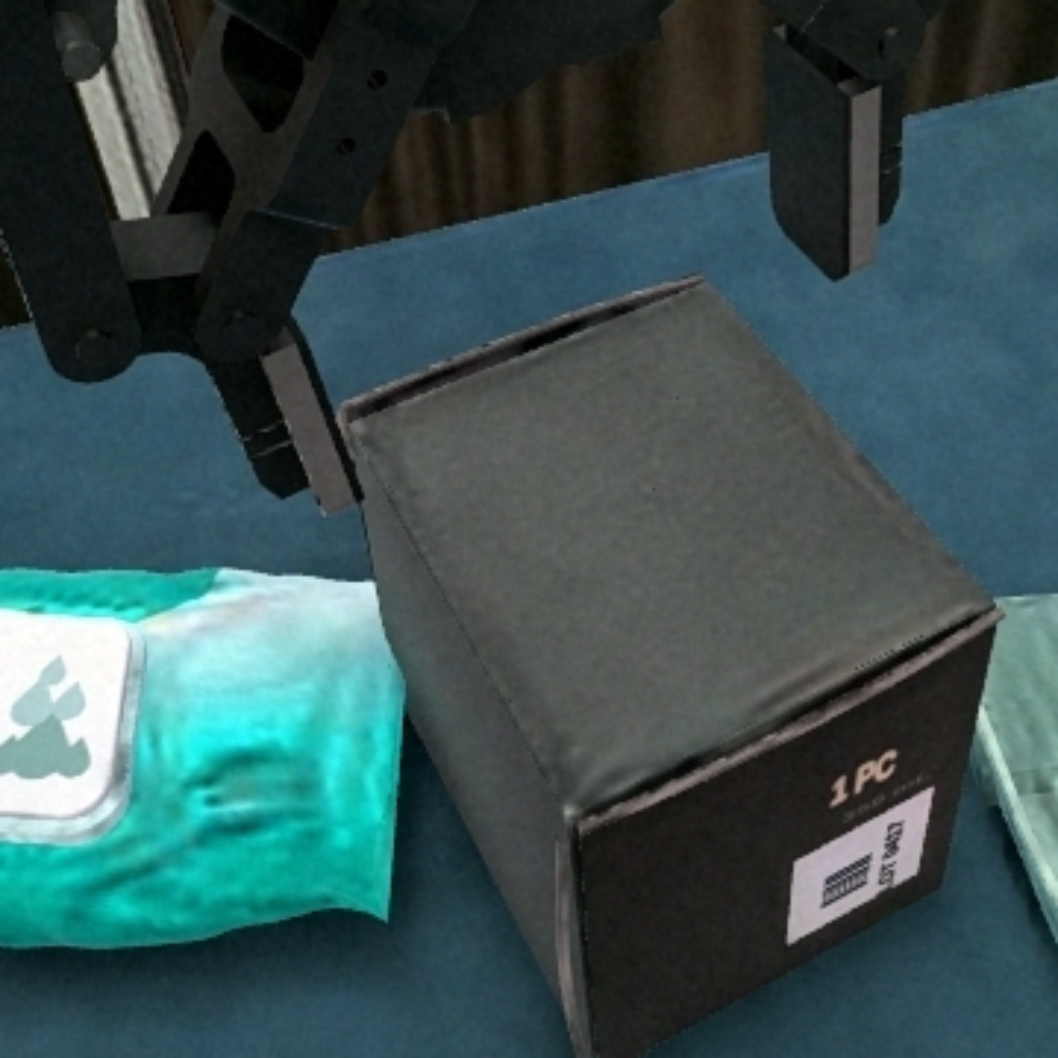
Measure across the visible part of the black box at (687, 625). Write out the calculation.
True span ≈ 14.5 cm
Edges: (539, 323), (843, 940)
Span in the image = √((843 − 539)² + (940 − 323)²) = 688 px
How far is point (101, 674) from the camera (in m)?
0.336
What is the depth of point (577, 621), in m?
0.276
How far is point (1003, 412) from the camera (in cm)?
43.5
